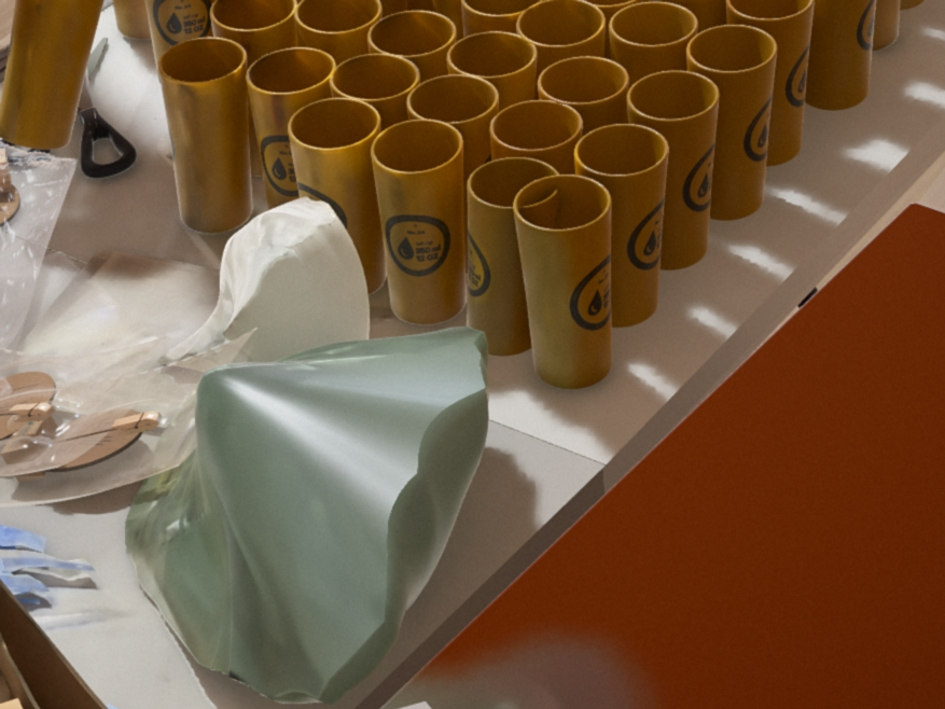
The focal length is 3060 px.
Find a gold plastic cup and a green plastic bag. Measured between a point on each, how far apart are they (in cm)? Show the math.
Gold plastic cup: at (435, 258), depth: about 217.3 cm
Green plastic bag: at (266, 569), depth: about 189.5 cm
Offset in the image plane: about 22.7 cm
Depth offset = 217.3 - 189.5 = 27.8 cm
Total distance = sqrt(offset in the image plane^2 + depth offset^2) = sqrt(22.7^2 + 27.8^2) = 35.9 cm
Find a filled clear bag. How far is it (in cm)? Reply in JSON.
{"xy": [28, 402], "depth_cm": 206.7}
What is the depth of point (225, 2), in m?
2.328
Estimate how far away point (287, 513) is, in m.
1.903
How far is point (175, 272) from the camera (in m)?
2.271
